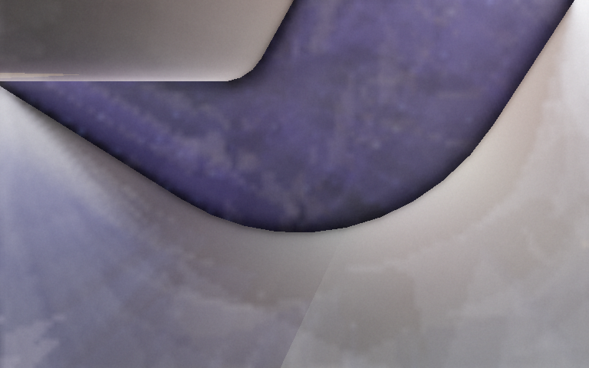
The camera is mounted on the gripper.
**Question:** Depth estimate for point (159, 202), please.
1. 0.12 m
2. 0.20 m
3. 0.07 m
4. 0.04 m
**Answer:** 1

**Question:** Give me the range from the camera to point (416, 4).
1. 0.12 m
2. 0.23 m
3. 0.06 m
**Answer:** 1

**Question:** How much distance separates the camera from point (168, 143)?
1. 0.13 m
2. 0.07 m
3. 0.04 m
**Answer:** 1

**Question:** Which is closer to where the photo was taken from, point (523, 288) or point (231, 234)?
1. point (523, 288)
2. point (231, 234)
**Answer:** 1

